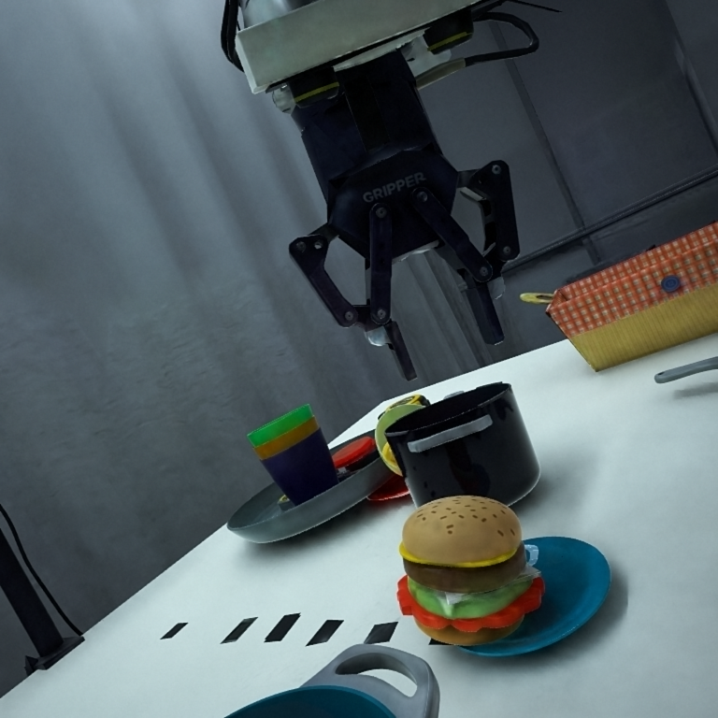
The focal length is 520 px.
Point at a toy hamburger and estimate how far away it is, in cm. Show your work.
Pixel: (485, 585)
Edge pixels: (405, 570), (539, 570)
Span in pixels = 539 - 405 = 134 px
Real span: about 7.0 cm
Distance from the camera = focal length * real span / span in pixels = 520 * 7.0 / 134 = 27.2 cm
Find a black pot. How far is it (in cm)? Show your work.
Pixel: (491, 466)
Edge pixels: (403, 477), (528, 432)
Span in pixels = sqrt((528 - 403)^2 + (477 - 432)^2) = 133 px
Real span: about 10.5 cm
Distance from the camera = focal length * real span / span in pixels = 520 * 10.5 / 133 = 41.1 cm
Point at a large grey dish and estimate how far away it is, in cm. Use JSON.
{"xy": [264, 517], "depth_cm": 66.9}
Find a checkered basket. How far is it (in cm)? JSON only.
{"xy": [640, 309], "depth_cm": 60.2}
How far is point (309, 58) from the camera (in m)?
0.211
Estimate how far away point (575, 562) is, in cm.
29.9
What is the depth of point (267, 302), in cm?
156.6
